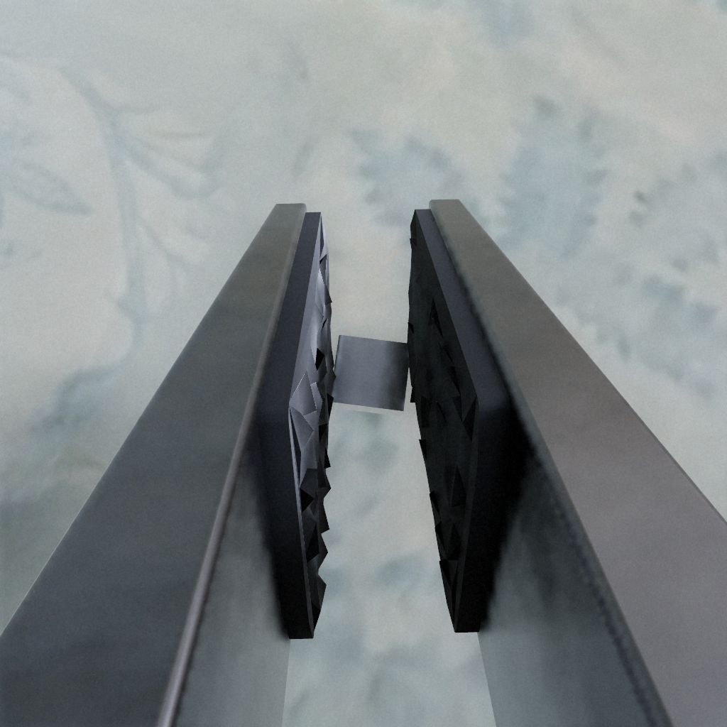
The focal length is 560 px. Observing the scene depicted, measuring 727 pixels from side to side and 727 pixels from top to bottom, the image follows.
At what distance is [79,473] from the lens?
0.11 m

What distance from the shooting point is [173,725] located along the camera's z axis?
0.062ft

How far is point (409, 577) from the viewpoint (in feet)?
0.35

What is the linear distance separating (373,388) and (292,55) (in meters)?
0.10

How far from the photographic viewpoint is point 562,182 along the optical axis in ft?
0.42

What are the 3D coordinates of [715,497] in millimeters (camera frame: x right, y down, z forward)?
(70, 26, 111)

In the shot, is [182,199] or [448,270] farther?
[182,199]

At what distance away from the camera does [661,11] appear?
0.14 metres

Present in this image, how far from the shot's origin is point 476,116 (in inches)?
5.18

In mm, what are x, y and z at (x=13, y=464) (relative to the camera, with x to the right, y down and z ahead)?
(-70, 20, 112)

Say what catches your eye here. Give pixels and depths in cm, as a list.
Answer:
- block (360,368): 7.9 cm

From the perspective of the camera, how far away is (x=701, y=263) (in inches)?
4.84

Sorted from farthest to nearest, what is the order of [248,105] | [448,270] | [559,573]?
[248,105] > [448,270] > [559,573]

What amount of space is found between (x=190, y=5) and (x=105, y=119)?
0.121 ft

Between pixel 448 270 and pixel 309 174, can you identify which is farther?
pixel 309 174

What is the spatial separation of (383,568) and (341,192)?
3.17 inches

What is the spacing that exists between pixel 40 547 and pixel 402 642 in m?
0.07

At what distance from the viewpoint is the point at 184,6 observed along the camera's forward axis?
139 millimetres
